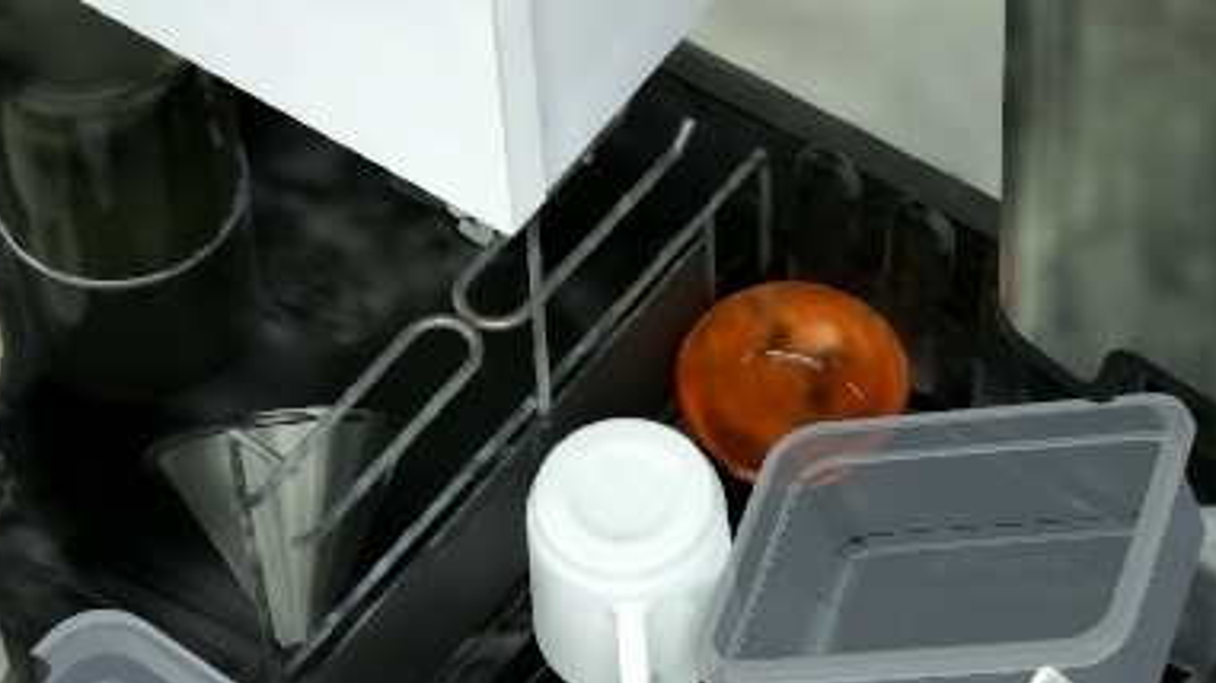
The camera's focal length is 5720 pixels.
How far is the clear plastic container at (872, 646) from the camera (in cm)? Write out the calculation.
Real size: about 18.4 cm
Edges: (712, 599), (1199, 557)
Apparent size = sqrt((1199 - 712)^2 + (599 - 557)^2) = 489 px
Depth = focal length * real size / apparent size = 5720 * 18.4 / 489 = 215.2 cm
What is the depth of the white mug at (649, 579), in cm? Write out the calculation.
Real size: about 7.2 cm
Edges: (529, 579), (718, 579)
Apparent size = 718 - 529 = 189 px
Depth = focal length * real size / apparent size = 5720 * 7.2 / 189 = 217.9 cm
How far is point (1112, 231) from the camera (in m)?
1.877
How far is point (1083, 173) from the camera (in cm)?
186.5
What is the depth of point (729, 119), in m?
2.335
